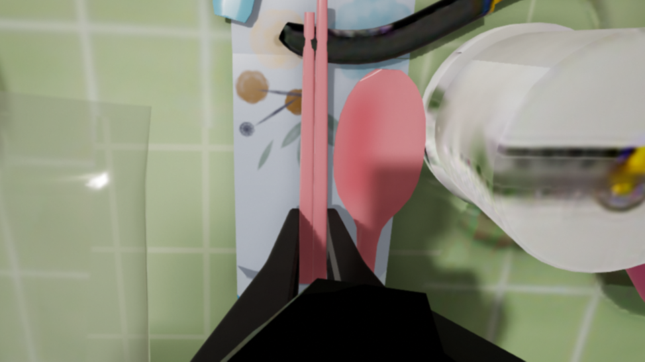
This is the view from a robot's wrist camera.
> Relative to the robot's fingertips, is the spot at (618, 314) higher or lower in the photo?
Lower.
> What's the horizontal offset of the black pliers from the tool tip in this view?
Right: 4.7 cm.
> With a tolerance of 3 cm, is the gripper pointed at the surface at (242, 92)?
No.
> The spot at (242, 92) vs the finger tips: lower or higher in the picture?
Higher.
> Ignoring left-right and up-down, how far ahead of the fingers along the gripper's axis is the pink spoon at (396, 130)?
Around 1.5 cm.
